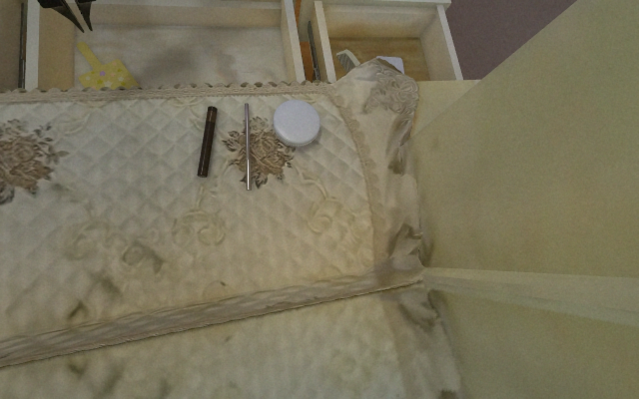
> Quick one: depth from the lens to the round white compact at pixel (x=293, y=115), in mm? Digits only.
451
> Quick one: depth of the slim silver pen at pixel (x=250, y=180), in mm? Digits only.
439
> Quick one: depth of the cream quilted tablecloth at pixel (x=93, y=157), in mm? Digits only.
411
